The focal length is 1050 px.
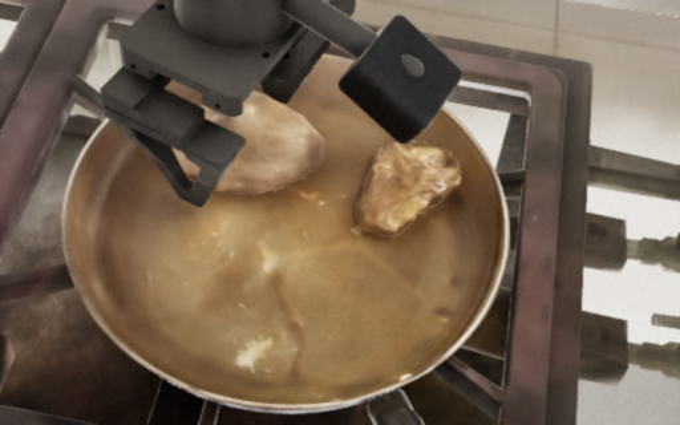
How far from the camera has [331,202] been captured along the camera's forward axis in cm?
56.1

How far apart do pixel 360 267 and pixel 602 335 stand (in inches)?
5.77

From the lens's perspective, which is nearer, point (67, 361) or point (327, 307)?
point (327, 307)

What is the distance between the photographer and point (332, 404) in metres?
0.459

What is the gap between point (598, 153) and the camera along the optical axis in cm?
65.1

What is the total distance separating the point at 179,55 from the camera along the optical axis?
0.469 metres

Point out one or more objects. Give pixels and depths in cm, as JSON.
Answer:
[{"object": "gas stove", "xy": [582, 246], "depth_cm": 56.3}]

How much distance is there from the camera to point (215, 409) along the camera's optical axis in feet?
1.598

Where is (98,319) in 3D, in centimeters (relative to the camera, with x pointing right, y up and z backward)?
(-10.9, -4.9, -47.6)

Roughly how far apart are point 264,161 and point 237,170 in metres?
0.016

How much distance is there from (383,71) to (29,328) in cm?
30.2

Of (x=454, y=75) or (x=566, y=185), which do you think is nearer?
(x=454, y=75)

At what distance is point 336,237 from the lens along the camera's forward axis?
0.548 metres

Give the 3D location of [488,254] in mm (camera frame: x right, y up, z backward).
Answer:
(75, -21, -534)

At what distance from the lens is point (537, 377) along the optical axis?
509 millimetres

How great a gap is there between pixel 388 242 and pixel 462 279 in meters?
0.044

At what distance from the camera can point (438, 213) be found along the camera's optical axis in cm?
56.1

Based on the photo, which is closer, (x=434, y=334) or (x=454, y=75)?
(x=454, y=75)
